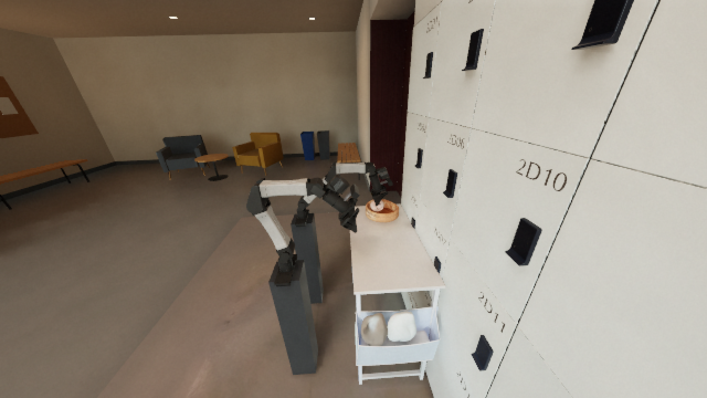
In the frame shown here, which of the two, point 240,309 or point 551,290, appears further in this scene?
point 240,309

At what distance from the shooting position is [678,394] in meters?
0.29

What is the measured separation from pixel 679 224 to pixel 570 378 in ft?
1.16

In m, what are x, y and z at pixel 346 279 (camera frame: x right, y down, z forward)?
(-0.066, 0.732, 2.017)

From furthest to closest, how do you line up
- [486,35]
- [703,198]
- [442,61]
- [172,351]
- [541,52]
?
[172,351], [442,61], [486,35], [541,52], [703,198]

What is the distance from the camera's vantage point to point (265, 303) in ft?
5.92

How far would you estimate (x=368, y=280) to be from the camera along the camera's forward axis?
1.00 m

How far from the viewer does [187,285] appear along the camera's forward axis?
6.570 feet

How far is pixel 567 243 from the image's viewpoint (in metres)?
0.43

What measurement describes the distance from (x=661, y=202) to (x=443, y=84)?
76.8 centimetres

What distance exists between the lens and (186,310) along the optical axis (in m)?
1.77

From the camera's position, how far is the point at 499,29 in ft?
1.88

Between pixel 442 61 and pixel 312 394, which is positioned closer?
pixel 442 61

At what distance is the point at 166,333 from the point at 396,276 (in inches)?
69.67

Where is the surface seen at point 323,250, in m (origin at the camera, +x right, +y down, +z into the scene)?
(-0.331, 0.559, 2.401)

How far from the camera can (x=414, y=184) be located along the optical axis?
1.33m

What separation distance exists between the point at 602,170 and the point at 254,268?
7.885 ft

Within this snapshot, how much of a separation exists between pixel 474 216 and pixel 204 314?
204.1cm

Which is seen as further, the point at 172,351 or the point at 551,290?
the point at 172,351

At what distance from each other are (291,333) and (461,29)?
152.5 cm

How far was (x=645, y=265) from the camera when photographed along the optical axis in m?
0.32

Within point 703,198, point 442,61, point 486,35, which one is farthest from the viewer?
point 442,61

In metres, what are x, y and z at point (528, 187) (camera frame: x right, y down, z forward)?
(0.404, -0.027, 0.510)
